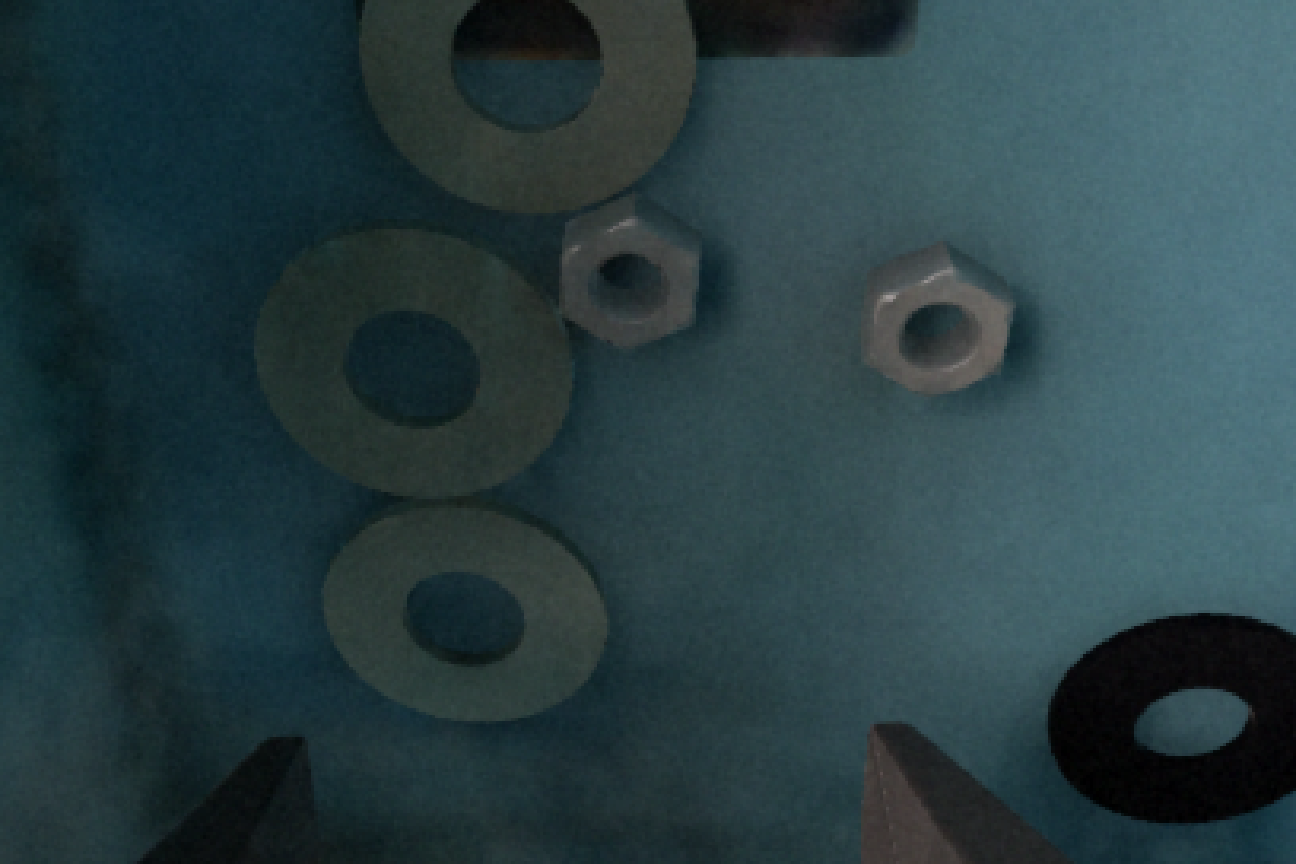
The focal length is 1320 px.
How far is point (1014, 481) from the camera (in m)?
0.11
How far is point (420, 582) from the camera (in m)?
0.12
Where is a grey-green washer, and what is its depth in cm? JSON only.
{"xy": [424, 65], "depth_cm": 9.2}
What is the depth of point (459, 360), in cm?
10.6
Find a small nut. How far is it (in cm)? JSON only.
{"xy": [916, 277], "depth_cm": 9.4}
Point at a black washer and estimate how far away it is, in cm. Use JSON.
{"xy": [1151, 665], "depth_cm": 11.3}
